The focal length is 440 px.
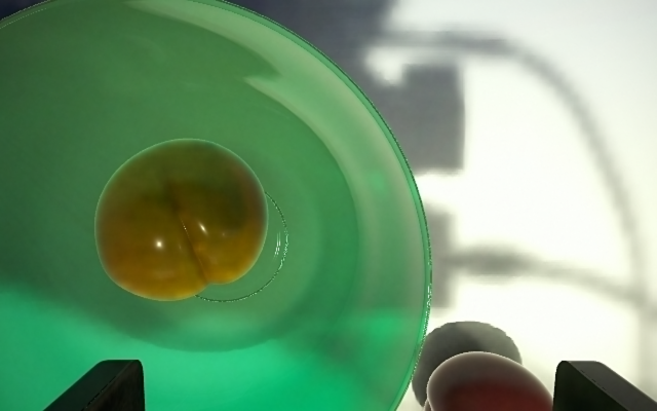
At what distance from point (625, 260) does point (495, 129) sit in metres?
0.09

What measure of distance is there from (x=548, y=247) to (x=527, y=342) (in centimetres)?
4.6

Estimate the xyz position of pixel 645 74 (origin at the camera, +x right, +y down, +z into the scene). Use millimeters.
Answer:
(139, -58, 192)

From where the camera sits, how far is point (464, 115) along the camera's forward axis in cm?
19.3

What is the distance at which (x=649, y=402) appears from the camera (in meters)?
0.06

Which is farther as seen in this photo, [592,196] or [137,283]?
[592,196]

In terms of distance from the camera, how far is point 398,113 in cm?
19.3

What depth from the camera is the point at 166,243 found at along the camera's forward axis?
135mm

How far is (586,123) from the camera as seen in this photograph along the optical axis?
7.64 inches

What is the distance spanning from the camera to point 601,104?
0.19 metres

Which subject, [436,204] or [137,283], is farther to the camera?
[436,204]

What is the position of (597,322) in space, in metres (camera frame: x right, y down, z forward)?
(0.126, 0.055, 0.205)

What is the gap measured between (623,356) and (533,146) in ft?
0.36

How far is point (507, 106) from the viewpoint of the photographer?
0.633 feet

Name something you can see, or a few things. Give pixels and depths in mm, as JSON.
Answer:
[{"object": "yellow fruit", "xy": [195, 230], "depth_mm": 138}]

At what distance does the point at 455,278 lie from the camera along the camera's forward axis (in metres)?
0.20

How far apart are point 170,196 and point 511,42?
15.5cm
